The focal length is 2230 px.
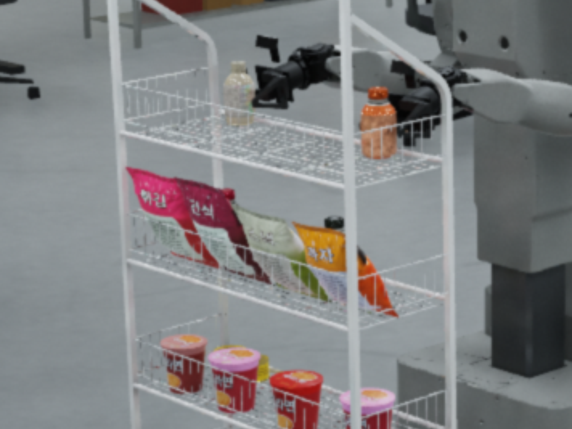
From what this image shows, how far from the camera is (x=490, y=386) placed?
4747mm

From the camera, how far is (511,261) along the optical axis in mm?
4746

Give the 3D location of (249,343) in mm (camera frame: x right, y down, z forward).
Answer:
(-96, 341, 5931)

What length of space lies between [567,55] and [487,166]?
0.971 feet

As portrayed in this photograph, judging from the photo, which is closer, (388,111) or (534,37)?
(388,111)

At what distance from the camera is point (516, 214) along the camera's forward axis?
471.0 cm

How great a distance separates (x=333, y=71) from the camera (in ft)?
15.082

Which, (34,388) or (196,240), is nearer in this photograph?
(196,240)

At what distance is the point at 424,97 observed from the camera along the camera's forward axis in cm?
421.7

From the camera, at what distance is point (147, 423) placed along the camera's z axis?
17.505ft

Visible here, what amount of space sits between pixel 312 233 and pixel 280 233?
0.096 m

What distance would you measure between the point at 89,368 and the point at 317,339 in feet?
2.043

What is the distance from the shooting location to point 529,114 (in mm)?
4391

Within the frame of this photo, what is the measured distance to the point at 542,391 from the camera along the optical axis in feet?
15.422

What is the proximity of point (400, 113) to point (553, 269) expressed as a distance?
0.699 m

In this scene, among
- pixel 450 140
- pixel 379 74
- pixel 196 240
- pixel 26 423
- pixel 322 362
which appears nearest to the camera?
pixel 450 140

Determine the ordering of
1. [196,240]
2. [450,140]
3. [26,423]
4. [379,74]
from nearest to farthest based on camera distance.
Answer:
1. [450,140]
2. [196,240]
3. [379,74]
4. [26,423]

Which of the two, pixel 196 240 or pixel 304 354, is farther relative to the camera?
pixel 304 354

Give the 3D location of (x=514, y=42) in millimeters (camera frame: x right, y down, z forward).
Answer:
(466, -350, 4544)

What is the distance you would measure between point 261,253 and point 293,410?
1.019ft

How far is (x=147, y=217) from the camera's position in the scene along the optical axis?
4.472 m

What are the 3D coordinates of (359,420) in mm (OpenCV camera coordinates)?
(133, 376, 4075)

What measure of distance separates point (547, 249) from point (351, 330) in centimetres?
83.4
